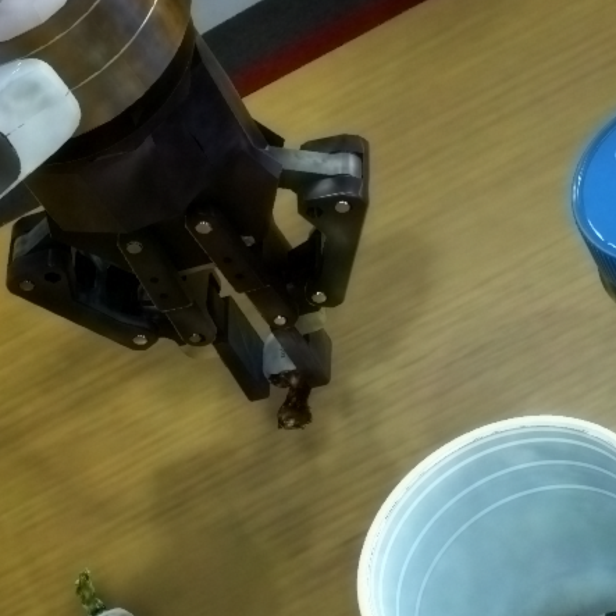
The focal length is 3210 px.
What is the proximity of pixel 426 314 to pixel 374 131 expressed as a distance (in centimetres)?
9.8

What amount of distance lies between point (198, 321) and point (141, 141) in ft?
0.374

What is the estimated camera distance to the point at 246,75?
2376 millimetres

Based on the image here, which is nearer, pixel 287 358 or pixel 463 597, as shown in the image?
pixel 463 597

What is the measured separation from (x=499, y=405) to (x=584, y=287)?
5.5 cm

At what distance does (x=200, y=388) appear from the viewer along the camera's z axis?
3.930 ft

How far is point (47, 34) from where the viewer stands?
946 millimetres

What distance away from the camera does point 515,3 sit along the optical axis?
1254mm

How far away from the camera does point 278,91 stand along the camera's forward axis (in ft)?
4.185

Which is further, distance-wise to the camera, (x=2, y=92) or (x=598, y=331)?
(x=598, y=331)

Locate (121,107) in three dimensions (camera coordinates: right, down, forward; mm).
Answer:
(-57, -61, 973)

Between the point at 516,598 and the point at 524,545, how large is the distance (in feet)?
0.070

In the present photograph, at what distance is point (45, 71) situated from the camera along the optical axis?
95.2 cm

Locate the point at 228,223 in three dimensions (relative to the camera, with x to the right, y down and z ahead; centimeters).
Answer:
(-2.6, -2.8, 105.3)

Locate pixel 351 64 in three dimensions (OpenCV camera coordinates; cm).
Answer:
(1.7, -9.6, 126.9)

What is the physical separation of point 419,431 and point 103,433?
0.427ft

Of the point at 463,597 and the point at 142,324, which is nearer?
the point at 463,597

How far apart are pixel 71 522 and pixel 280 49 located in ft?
4.030

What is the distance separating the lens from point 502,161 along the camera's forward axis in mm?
1207

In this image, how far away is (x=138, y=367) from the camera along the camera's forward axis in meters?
1.216

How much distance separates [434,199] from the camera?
3.966ft
